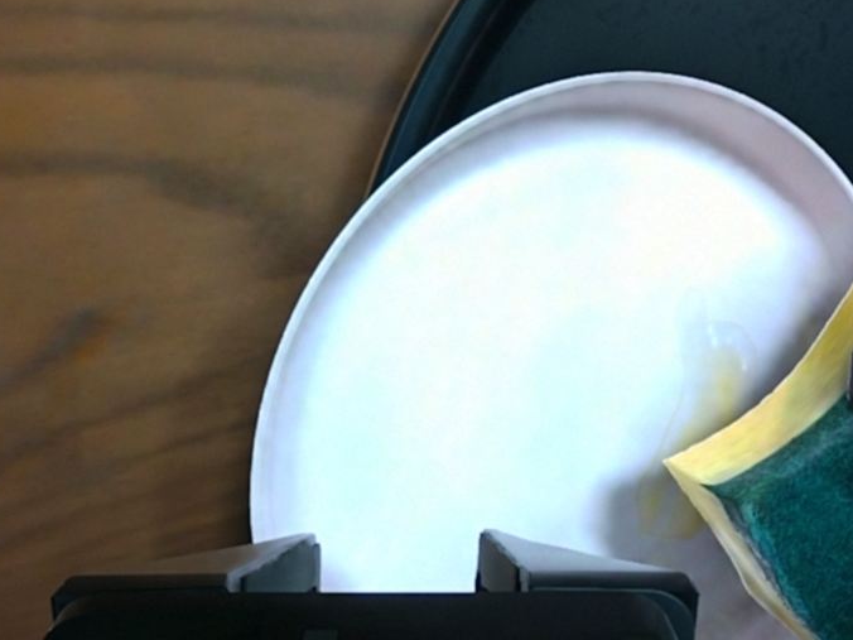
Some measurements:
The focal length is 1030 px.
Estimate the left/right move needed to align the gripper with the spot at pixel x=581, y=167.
right by 4 cm
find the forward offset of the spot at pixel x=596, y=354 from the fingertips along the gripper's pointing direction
8 cm
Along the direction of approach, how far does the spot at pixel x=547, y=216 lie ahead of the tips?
7 cm
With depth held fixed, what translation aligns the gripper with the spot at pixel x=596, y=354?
right by 5 cm, up by 2 cm
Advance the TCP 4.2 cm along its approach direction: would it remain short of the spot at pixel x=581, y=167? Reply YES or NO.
YES
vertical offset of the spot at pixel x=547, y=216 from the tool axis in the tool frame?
up by 6 cm
